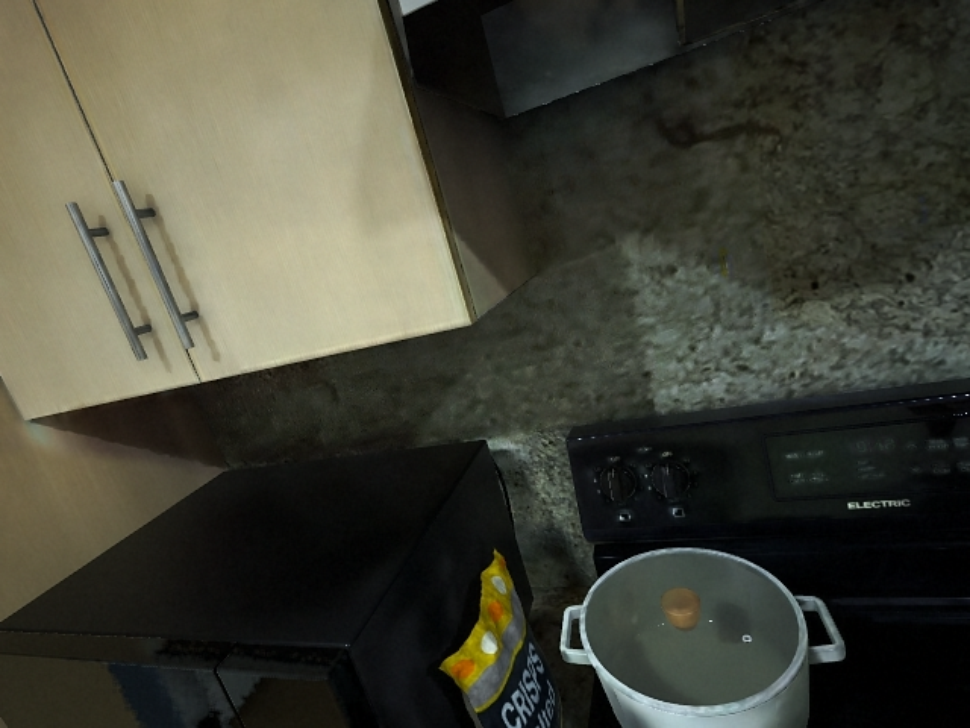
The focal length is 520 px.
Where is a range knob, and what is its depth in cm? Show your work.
Position in the image: (620, 487)
Opposite edges: (604, 469), (631, 495)
Size in pixels = √((631 − 604)² + (495 − 469)²) = 37 px
Actual size ≈ 5.1 cm
Distance = focal length × actual size / size in pixels = 520 × 5.1 / 37 = 71.7 cm
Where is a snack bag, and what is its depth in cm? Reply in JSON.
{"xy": [522, 686], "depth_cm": 59.0}
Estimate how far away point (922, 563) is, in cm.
66.1
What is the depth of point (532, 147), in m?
0.74
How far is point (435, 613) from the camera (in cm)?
63.4
